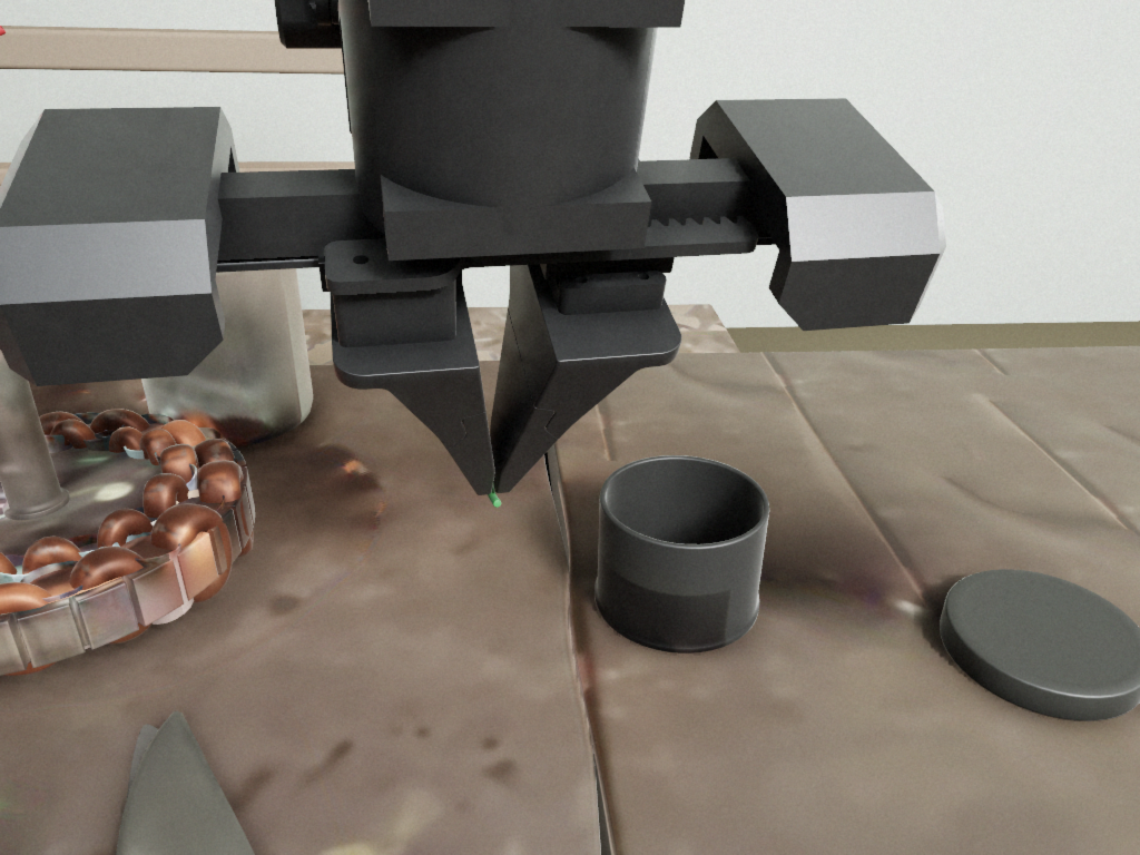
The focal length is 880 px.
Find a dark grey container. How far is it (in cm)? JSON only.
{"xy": [660, 552], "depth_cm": 28.1}
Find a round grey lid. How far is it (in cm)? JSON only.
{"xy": [1068, 640], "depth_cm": 29.0}
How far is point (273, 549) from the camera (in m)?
0.350
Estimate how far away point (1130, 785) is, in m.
0.253
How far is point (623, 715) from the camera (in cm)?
27.5
